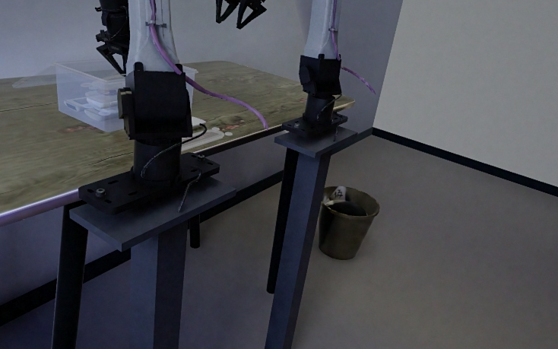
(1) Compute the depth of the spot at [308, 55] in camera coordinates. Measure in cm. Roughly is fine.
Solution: 91
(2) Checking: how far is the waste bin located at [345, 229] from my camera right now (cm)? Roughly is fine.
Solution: 176
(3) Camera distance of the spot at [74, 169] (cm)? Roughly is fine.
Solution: 68
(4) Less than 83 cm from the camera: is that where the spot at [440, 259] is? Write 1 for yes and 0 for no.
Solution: 0
